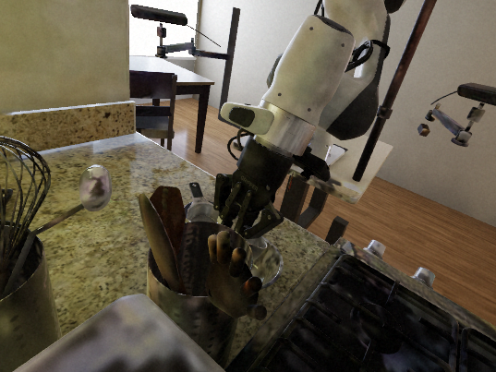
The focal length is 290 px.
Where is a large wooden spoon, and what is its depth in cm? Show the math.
Pixel: (159, 252)
Edge pixels: (143, 193), (176, 292)
Apparent size = √((176 - 143)² + (292 - 193)²) = 104 px
Real size ≈ 9.9 cm
Distance from the camera = focal length · real size / apparent size = 290 · 9.9 / 104 = 27.6 cm
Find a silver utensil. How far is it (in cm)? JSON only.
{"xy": [93, 201], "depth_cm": 32.2}
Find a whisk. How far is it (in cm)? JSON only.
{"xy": [0, 280], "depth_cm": 28.8}
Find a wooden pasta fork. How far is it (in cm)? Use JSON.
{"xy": [243, 289], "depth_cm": 19.9}
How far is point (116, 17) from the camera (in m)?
0.772
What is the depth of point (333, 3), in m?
0.525
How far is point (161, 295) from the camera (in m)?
0.282
